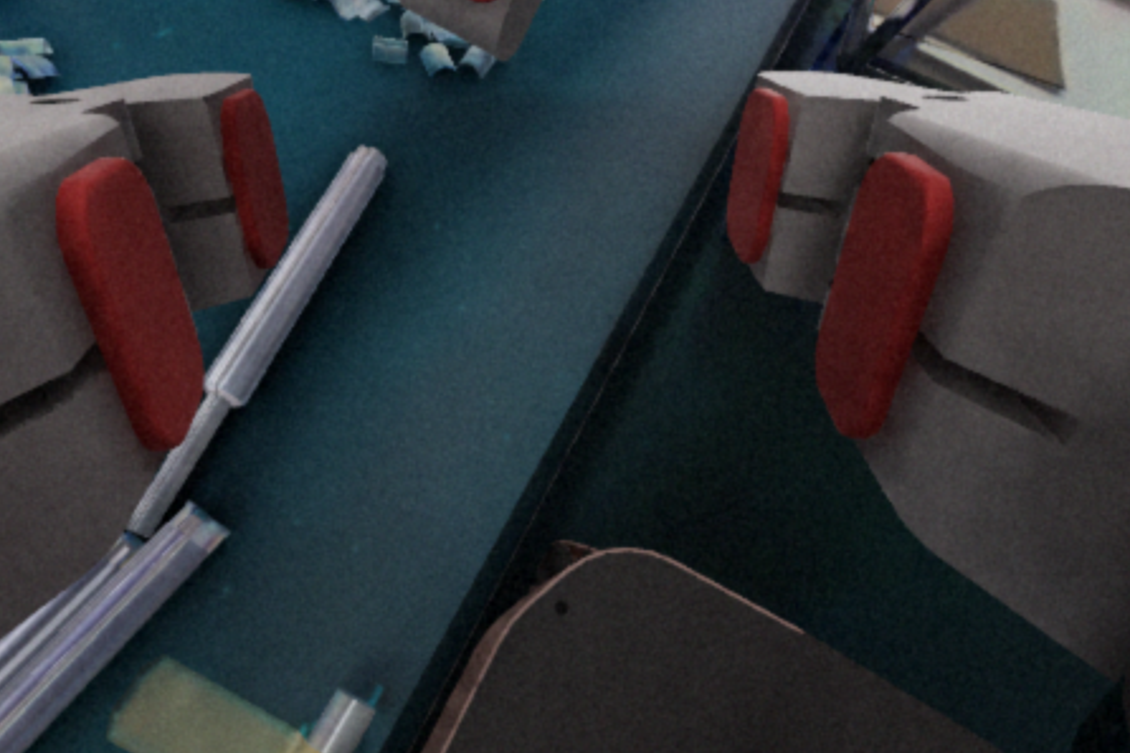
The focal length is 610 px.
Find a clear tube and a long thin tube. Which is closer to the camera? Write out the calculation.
Clear tube: pixel (247, 361), depth ≈ 16.3 cm
Long thin tube: pixel (11, 706), depth ≈ 12.5 cm
Compare the depths: 12.5 < 16.3
Closer to the camera: long thin tube
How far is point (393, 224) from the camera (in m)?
0.20
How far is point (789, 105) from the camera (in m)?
0.11
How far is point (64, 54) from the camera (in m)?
0.21
